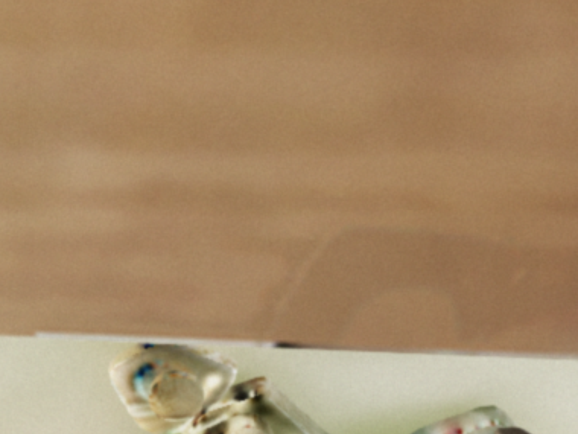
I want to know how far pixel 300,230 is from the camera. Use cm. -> The depth is 10.8cm.
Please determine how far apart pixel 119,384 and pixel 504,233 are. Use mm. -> Somewhere around 47mm.
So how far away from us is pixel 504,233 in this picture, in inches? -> Around 4.3in.
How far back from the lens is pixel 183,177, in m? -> Its depth is about 0.105m.
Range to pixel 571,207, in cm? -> Pixel 571,207 sits about 10.9cm away.
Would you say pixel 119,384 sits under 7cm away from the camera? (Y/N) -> N
